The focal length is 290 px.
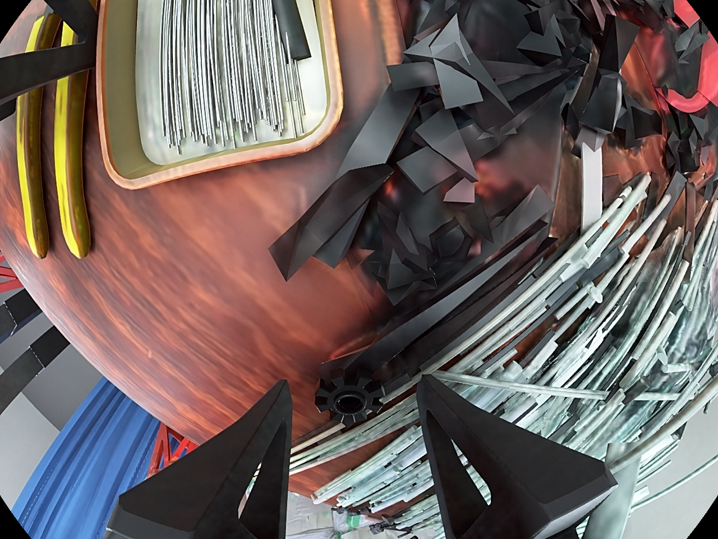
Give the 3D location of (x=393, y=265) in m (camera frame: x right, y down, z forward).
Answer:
(0.010, -0.001, 0.083)

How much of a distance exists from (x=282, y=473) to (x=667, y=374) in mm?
194

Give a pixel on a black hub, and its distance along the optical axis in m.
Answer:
(350, 391), 0.098 m

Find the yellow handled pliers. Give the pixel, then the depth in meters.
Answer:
(67,151), 0.065 meters

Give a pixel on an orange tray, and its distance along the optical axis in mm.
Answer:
(242,88), 70 mm

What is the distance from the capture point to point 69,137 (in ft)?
0.209

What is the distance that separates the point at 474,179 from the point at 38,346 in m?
0.665

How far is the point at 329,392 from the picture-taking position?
0.098 metres

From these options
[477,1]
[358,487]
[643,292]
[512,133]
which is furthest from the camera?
[358,487]

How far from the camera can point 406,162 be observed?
0.076m

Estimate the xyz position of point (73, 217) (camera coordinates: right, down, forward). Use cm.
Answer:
(-11.3, -2.1, 7.5)

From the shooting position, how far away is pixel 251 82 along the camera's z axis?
0.071 meters

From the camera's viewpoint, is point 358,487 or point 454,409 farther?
point 358,487

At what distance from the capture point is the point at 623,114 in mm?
75

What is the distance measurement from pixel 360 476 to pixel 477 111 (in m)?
0.171

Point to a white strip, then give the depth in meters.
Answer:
[592, 208], 0.082 meters

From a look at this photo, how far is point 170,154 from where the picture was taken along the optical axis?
77 millimetres

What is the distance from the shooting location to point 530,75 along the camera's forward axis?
0.069 meters

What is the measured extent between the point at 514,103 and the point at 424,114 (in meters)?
0.029

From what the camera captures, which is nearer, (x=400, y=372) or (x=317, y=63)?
(x=317, y=63)

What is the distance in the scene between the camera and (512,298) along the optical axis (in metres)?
0.093
